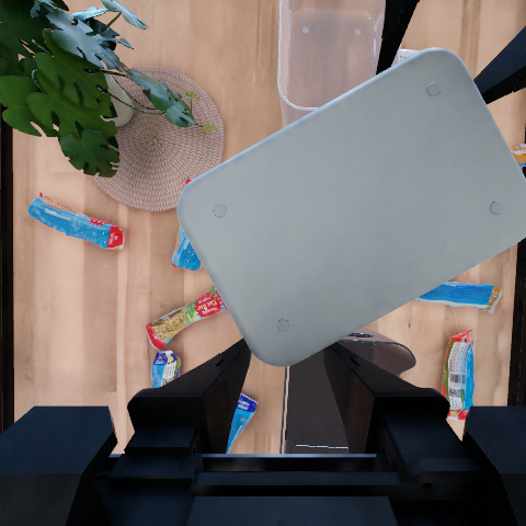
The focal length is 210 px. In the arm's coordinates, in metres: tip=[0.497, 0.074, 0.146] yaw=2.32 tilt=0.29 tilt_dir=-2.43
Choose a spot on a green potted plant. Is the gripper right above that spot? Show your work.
Green potted plant: at (93, 101)
Where the gripper would land: (284, 297)
Error right in the picture ~ -0.176 m
Error up in the picture ~ 0.202 m
Picture right, in the arm's axes = (cos(yaw), sin(yaw)) = (cos(2.32), sin(2.32)) = (-0.681, 0.732)
Picture up, in the arm's axes = (-sin(yaw), cos(yaw)) = (-0.732, -0.681)
Move = error right * picture right + error up * picture up = -0.176 * (-0.681, 0.732) + 0.202 * (-0.732, -0.681) = (-0.028, -0.266) m
Goal = tip + move = (0.497, 0.074) + (-0.028, -0.266) = (0.469, -0.192) m
Distance to move = sqrt((-0.028)**2 + (-0.266)**2) = 0.267 m
Lined up (within 0.02 m)? 0.267 >= 0.02, so no
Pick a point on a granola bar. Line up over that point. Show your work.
Granola bar: at (184, 315)
Where the gripper would land: (284, 297)
Error right in the picture ~ -0.132 m
Error up in the picture ~ -0.018 m
Picture right, in the arm's axes = (cos(yaw), sin(yaw)) = (cos(2.32), sin(2.32)) = (-0.681, 0.732)
Picture up, in the arm's axes = (-sin(yaw), cos(yaw)) = (-0.732, -0.681)
Move = error right * picture right + error up * picture up = -0.132 * (-0.681, 0.732) + (-0.018) * (-0.732, -0.681) = (0.103, -0.084) m
Goal = tip + move = (0.497, 0.074) + (0.103, -0.084) = (0.600, -0.010) m
Distance to move = sqrt(0.103**2 + (-0.084)**2) = 0.133 m
Lined up already (within 0.02 m)? 0.133 >= 0.02, so no
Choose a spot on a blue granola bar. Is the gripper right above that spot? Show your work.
Blue granola bar: at (96, 233)
Where the gripper would land: (284, 297)
Error right in the picture ~ -0.245 m
Error up in the picture ~ 0.089 m
Picture right, in the arm's axes = (cos(yaw), sin(yaw)) = (cos(2.32), sin(2.32)) = (-0.681, 0.732)
Picture up, in the arm's axes = (-sin(yaw), cos(yaw)) = (-0.732, -0.681)
Move = error right * picture right + error up * picture up = -0.245 * (-0.681, 0.732) + 0.089 * (-0.732, -0.681) = (0.102, -0.240) m
Goal = tip + move = (0.497, 0.074) + (0.102, -0.240) = (0.599, -0.166) m
Distance to move = sqrt(0.102**2 + (-0.240)**2) = 0.261 m
Lined up (within 0.02 m)? 0.261 >= 0.02, so no
